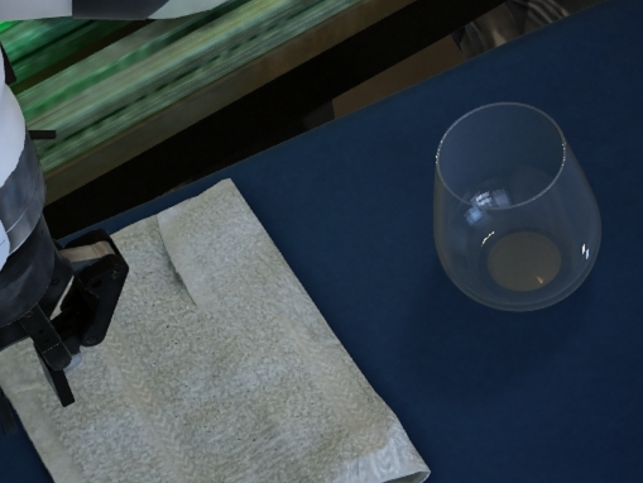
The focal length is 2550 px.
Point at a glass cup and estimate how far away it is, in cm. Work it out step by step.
Pixel: (490, 225)
Edge pixels: (517, 102), (517, 310)
Apparent size = 310 - 102 = 208 px
True size: about 11.0 cm
Depth = focal length * true size / apparent size = 2550 * 11.0 / 208 = 134.9 cm
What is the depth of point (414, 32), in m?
1.698
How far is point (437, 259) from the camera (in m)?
1.406
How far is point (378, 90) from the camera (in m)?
2.602
